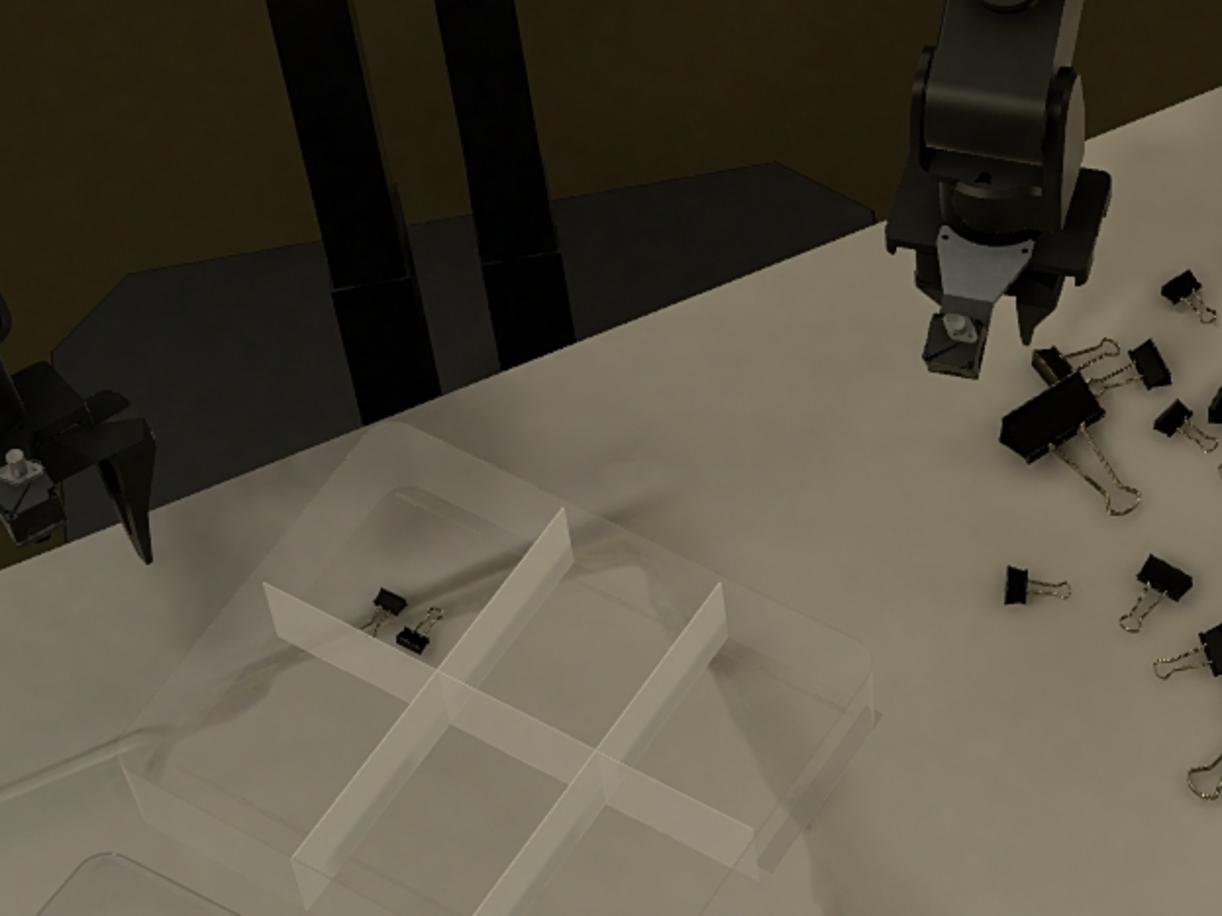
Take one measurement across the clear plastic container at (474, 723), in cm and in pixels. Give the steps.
True size ≈ 32.0 cm
Opposite edges: (225, 604), (776, 867)
Size in pixels = √((776 - 225)² + (867 - 604)²) = 611 px
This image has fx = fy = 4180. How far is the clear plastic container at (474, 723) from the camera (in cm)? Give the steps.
Depth = focal length · true size / size in pixels = 4180 · 32.0 / 611 = 218.9 cm
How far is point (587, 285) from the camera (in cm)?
301.2
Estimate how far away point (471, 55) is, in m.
2.432
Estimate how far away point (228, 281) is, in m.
3.046
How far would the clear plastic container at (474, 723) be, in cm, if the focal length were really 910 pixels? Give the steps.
Depth = focal length · true size / size in pixels = 910 · 32.0 / 611 = 47.7 cm
